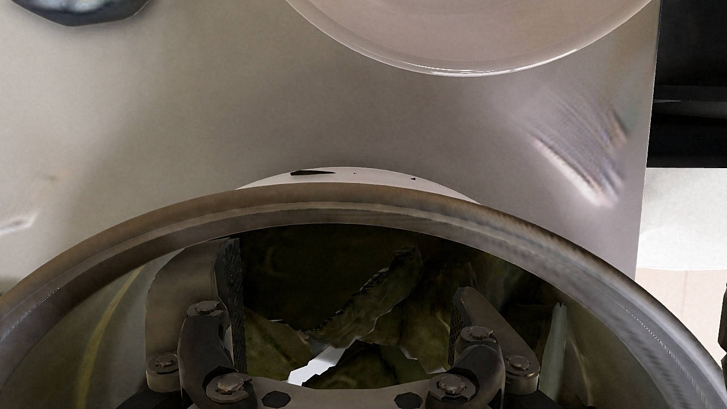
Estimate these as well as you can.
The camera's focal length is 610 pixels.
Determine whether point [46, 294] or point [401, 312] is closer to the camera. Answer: point [46, 294]
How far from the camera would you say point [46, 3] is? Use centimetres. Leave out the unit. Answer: 24.0
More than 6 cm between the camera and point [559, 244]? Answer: Yes
